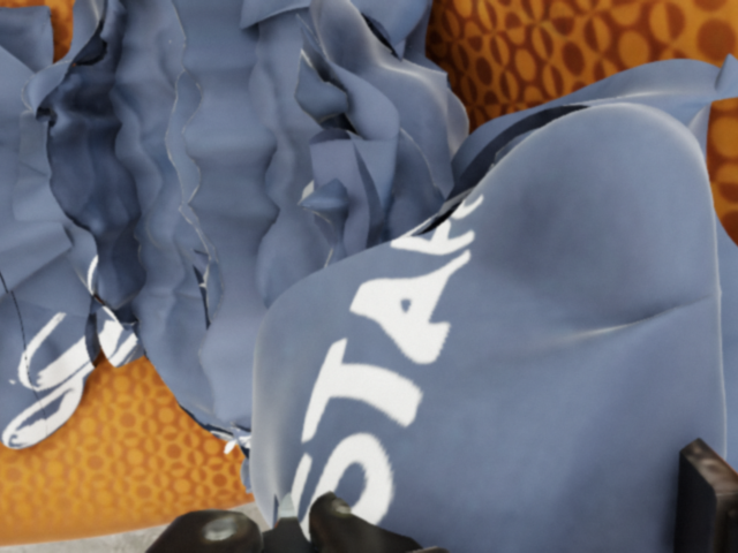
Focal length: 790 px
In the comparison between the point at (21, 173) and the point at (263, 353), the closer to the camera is the point at (263, 353).
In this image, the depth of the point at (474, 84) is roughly 0.353 m.
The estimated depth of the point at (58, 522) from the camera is 0.634 m.
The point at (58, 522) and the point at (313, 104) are 0.543 m apart.
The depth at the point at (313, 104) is 0.208 m.
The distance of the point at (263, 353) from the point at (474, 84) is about 0.210 m.
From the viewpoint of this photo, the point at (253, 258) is 0.388 m away.
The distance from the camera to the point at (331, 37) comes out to 0.246 m.
